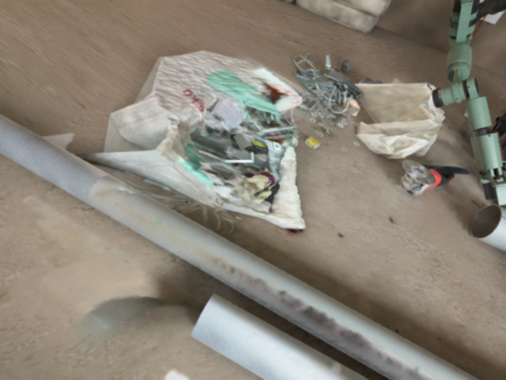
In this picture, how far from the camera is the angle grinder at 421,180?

87.5 cm

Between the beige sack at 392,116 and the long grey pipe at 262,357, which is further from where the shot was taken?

The beige sack

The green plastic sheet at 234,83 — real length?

27.0 cm

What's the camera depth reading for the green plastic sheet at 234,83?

97.3 cm

